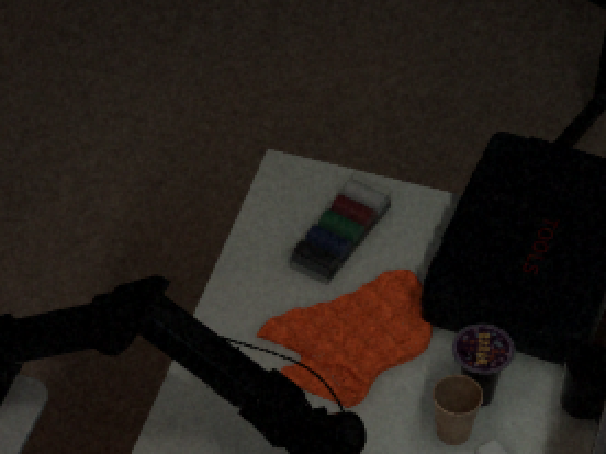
how far away is the dark cup at (473, 347) from the camera in this shot
(Unit: m) Roughly is fine. Answer in JSON. Answer: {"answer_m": 3.1}
how far away is the tool case at (517, 259) from the camera in this shot
(Unit: m) Roughly is fine. Answer in JSON. Answer: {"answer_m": 3.2}
how far away is the beige paper cup at (449, 404) from the camera in this shot
(Unit: m) Roughly is fine. Answer in JSON. Answer: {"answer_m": 3.1}
how far away is pixel (299, 382) from the camera in this shot
(Unit: m) Roughly is fine. Answer in JSON. Answer: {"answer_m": 3.1}
how far away is the orange cloth at (343, 334) from the camera in this shot
(Unit: m) Roughly is fine. Answer in JSON. Answer: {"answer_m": 3.2}
how far away is pixel (198, 167) from the camera in this shot
(Unit: m) Roughly is fine. Answer in JSON. Answer: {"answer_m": 4.5}
